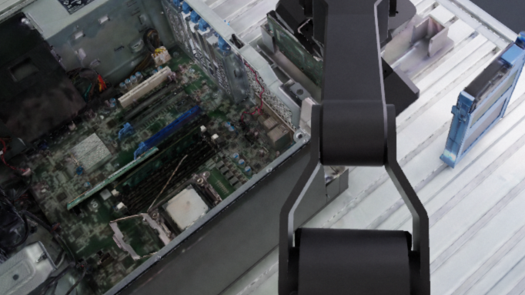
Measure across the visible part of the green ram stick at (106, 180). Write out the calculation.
Physical span ≈ 13.3 cm
Endpoints: (67, 207), (157, 147)
Span in pixels = √((157 - 67)² + (207 - 147)²) = 108 px
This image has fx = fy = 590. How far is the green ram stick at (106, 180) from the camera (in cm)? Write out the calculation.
Depth = focal length × physical span / span in pixels = 590 × 13.3 / 108 = 72.7 cm
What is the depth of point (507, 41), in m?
0.890
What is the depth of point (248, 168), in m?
0.763
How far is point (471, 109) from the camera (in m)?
0.659
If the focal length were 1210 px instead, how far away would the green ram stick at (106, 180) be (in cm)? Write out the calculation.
Depth = focal length × physical span / span in pixels = 1210 × 13.3 / 108 = 149.0 cm
